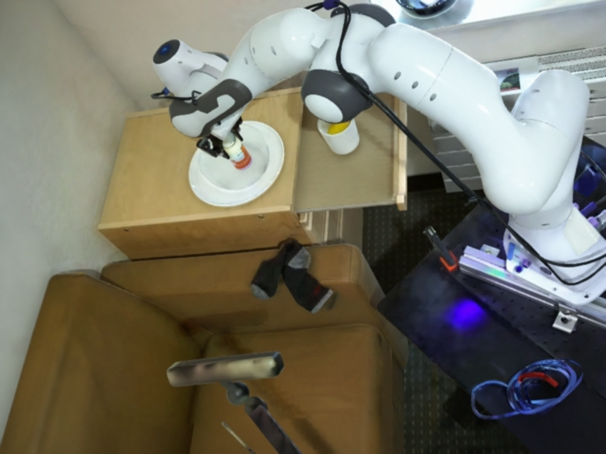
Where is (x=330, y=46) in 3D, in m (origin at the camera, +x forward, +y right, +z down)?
(1.099, 0.044, -0.290)

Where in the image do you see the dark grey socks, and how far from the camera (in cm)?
(296,255), 159.7 cm

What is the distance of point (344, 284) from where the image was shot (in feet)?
5.17

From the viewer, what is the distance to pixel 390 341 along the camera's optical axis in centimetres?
188.0

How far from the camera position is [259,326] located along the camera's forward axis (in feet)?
6.07

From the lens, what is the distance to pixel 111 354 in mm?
1609

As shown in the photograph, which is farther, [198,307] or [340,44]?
[198,307]

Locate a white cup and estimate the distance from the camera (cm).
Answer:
(349,137), 169.1 cm

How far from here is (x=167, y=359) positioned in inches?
68.45

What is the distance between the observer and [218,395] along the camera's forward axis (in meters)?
1.78

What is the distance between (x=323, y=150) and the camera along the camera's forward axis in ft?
5.85

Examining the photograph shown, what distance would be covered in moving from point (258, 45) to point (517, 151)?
18.15 inches

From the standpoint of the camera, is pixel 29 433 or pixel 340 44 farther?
pixel 29 433

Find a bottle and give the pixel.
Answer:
[229,145]

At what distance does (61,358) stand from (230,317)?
0.45 meters

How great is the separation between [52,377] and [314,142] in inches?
33.61

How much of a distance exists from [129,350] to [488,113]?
1.05m

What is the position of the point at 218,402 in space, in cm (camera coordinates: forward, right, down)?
(177.2, -21.7, 45.3)

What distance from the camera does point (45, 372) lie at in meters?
1.49

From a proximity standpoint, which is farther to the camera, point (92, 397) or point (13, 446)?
point (92, 397)
